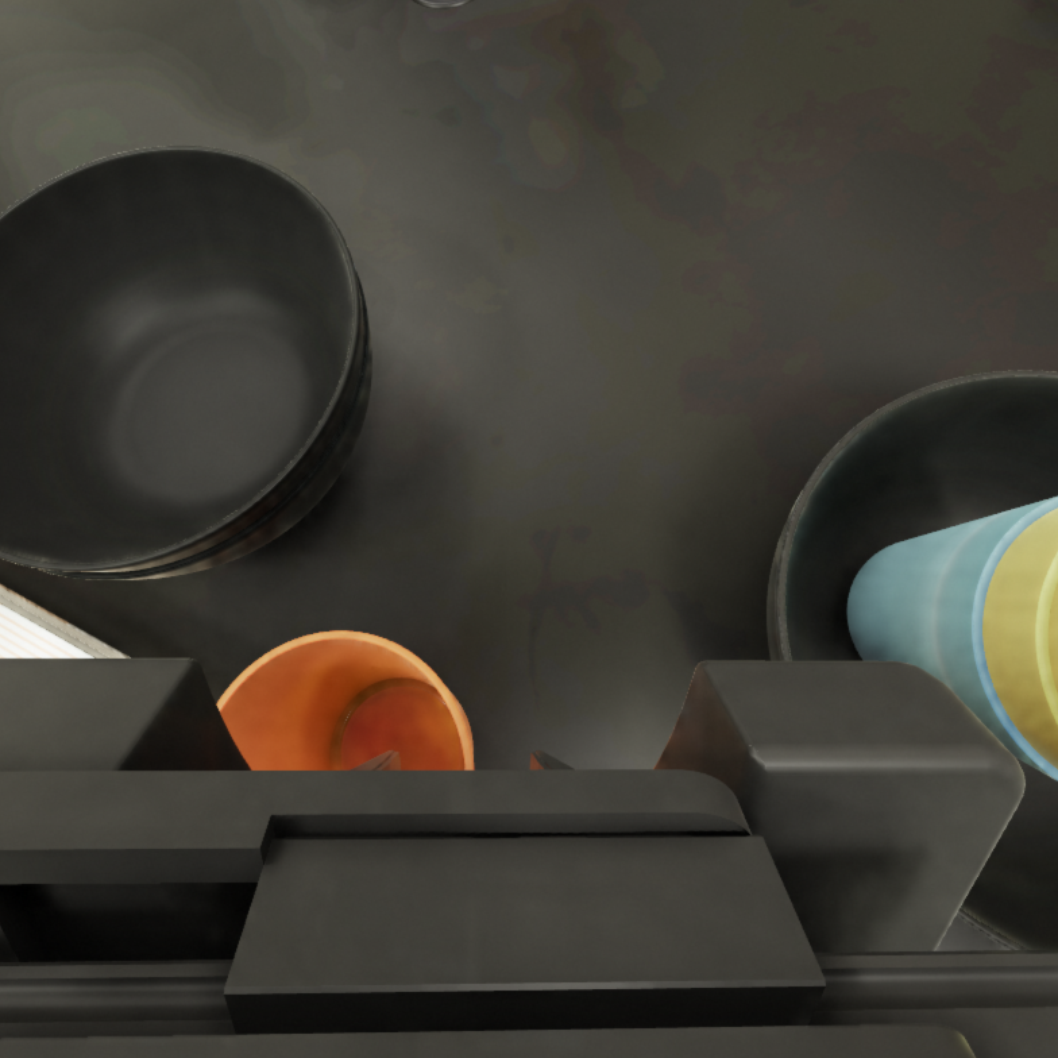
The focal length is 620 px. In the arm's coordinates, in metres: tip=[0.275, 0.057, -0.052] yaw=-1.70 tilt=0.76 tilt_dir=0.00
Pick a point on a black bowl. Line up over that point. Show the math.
Black bowl: pixel (91, 344)
Going straight down, the gripper lands at: (471, 759)
Gap right in the picture: about -0.184 m
Gap up in the picture: about 0.167 m
Picture right, in the arm's axes = (cos(yaw), sin(yaw)) = (cos(-1.70), sin(-1.70)) = (-0.129, -0.992)
Picture up, in the arm's axes = (-sin(yaw), cos(yaw)) = (0.992, -0.129)
Move = gap right * picture right + gap up * picture up = -0.184 * (-0.129, -0.992) + 0.167 * (0.992, -0.129) = (0.189, 0.161) m
Target = tip + move = (0.275, 0.057) + (0.189, 0.161) = (0.464, 0.218) m
Distance to move = sqrt(0.189^2 + 0.161^2) = 0.248 m
Lined up already (within 0.02 m)? 0.248 >= 0.02, so no
